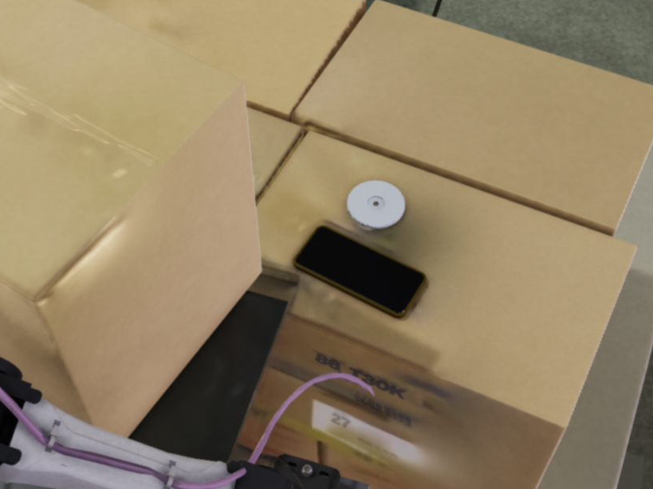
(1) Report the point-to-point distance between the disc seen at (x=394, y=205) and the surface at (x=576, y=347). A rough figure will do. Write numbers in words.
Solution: thirty-one centimetres
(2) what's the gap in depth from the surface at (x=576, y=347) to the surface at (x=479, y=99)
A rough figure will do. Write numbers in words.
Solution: twenty-three centimetres
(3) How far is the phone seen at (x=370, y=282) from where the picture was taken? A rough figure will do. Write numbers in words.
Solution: one hundred twenty-four centimetres
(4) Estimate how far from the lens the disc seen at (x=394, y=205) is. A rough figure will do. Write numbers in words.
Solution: one hundred thirty-two centimetres
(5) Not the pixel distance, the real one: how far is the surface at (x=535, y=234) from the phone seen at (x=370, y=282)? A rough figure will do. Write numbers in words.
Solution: twenty-four centimetres
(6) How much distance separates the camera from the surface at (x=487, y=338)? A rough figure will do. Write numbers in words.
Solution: one hundred twenty-one centimetres
